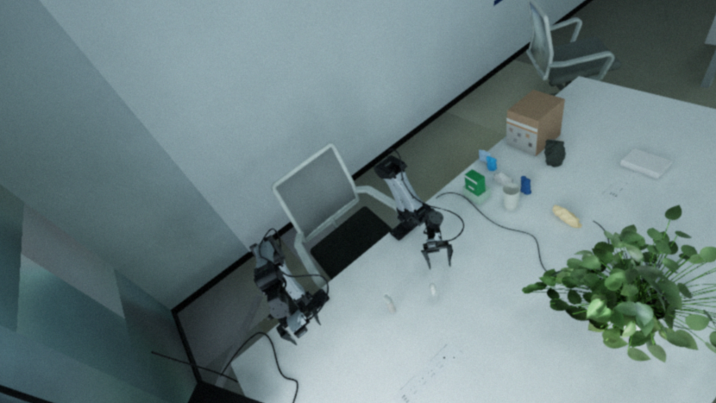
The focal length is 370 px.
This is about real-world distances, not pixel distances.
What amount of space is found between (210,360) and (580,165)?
249.0 centimetres

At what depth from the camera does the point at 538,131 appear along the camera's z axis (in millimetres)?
1813

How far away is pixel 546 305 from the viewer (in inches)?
56.13

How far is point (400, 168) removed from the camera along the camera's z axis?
154.6 centimetres

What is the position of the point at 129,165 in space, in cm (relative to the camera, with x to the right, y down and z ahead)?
(-133.6, -21.1, 213.0)

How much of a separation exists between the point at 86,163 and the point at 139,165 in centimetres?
25.7

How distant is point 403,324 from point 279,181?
0.962 metres

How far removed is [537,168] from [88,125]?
7.618 ft

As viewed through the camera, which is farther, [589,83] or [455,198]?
[589,83]

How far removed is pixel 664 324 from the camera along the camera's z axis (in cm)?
128.6

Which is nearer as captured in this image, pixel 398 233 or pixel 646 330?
pixel 646 330

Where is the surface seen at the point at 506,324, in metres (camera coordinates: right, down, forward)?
(0.552, 0.461, 1.418)

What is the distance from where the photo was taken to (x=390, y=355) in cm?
145.5

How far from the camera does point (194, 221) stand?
8.380ft

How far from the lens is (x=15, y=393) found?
76.8 cm

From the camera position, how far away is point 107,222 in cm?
220.7

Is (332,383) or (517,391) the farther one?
(332,383)
